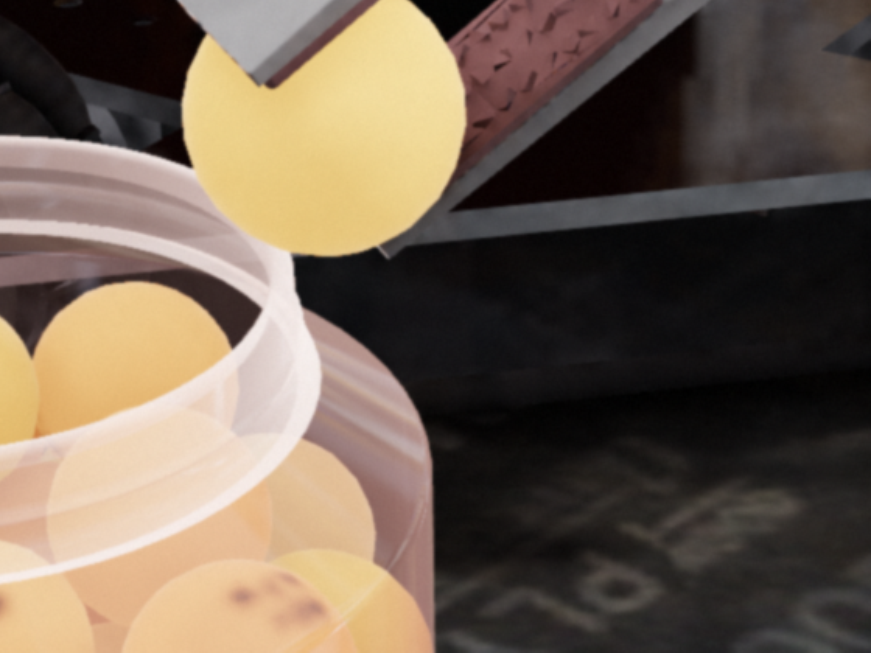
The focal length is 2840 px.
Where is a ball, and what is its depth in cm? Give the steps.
Position in the image: (381, 86)
Edge pixels: (193, 164), (464, 100)
Size in pixels = √((464 - 193)² + (164 - 100)²) = 278 px
True size ≈ 3.9 cm
Depth = focal length × true size / size in pixels = 2840 × 3.9 / 278 = 39.8 cm
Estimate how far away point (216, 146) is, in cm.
39.2
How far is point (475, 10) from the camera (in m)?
0.82
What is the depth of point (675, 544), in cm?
78.6
